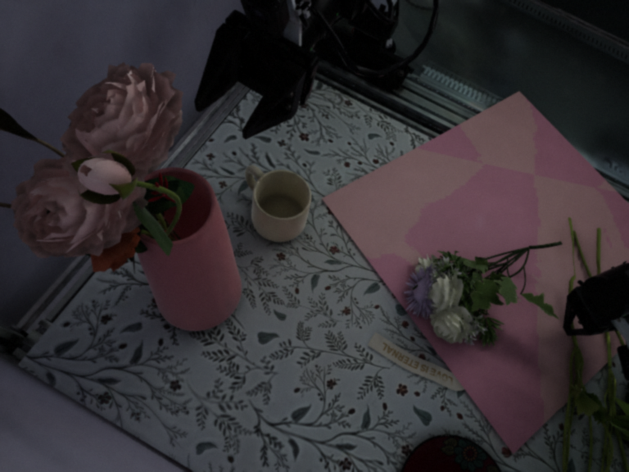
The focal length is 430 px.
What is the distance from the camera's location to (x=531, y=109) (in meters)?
0.927

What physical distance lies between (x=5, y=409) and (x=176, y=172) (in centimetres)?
24.5

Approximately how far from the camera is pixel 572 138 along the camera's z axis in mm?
915

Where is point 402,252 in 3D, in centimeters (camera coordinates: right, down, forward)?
(15.1, 2.9, 74.6)

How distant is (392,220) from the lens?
0.770m

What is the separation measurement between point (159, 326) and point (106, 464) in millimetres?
301

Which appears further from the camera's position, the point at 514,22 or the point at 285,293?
the point at 514,22

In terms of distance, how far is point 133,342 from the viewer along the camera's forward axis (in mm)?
627

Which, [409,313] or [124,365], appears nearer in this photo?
[124,365]

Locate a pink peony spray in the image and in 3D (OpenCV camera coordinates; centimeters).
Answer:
(92, 187), at (-11.5, -2.5, 22.6)

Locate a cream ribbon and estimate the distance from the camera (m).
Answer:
(391, 354), 0.670 m

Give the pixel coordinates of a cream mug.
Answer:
[281, 196]

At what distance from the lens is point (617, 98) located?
39.14 inches

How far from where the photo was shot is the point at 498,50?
3.296 ft

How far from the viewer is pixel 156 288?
0.511 m

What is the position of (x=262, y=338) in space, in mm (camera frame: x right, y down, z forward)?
(-78, 155, 655)

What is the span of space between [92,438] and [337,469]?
12.83 inches

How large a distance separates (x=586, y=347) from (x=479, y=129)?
0.450 m

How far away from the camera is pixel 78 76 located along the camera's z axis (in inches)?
21.04

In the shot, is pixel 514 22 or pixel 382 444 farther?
pixel 514 22
